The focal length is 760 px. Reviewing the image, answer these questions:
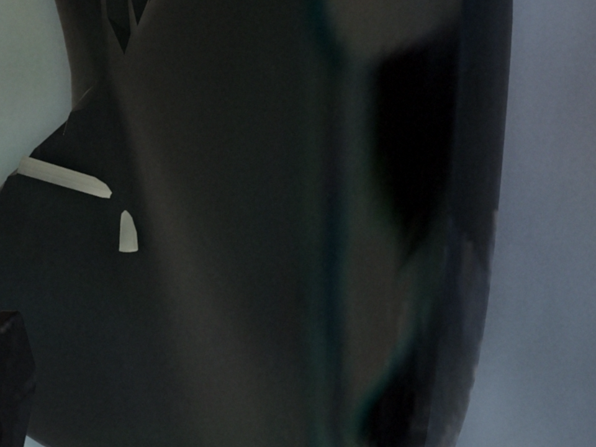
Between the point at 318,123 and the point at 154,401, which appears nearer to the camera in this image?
the point at 318,123

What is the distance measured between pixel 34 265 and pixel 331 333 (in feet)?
0.35

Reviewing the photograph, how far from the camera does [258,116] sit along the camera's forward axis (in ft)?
0.46

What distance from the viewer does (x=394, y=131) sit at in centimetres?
12.9

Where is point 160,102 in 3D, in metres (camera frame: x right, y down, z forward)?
(-0.030, -0.027, 0.167)

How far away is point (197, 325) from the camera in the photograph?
18.5cm

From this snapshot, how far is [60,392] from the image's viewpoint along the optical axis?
0.23 meters

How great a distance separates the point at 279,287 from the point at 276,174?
0.072 feet

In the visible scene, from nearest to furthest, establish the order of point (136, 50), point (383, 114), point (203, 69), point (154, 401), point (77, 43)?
1. point (383, 114)
2. point (203, 69)
3. point (136, 50)
4. point (77, 43)
5. point (154, 401)

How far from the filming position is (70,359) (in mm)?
223

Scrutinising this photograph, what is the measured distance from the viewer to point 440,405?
15.7 cm

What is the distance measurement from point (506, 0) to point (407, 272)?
60 millimetres

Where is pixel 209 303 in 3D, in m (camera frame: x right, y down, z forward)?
(-0.020, 0.018, 0.171)

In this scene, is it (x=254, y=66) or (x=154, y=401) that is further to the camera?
(x=154, y=401)

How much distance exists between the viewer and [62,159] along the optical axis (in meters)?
0.20

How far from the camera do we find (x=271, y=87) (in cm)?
13.7

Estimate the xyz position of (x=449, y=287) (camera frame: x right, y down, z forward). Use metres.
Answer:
(0.028, 0.012, 0.143)

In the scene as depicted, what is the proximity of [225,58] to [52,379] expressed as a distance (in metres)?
0.13

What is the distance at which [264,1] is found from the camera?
0.14m

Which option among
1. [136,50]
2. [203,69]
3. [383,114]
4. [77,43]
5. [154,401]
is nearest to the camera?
[383,114]

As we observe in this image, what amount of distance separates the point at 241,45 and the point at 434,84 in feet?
0.12

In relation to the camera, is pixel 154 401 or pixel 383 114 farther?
pixel 154 401

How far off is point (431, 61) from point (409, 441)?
76 mm
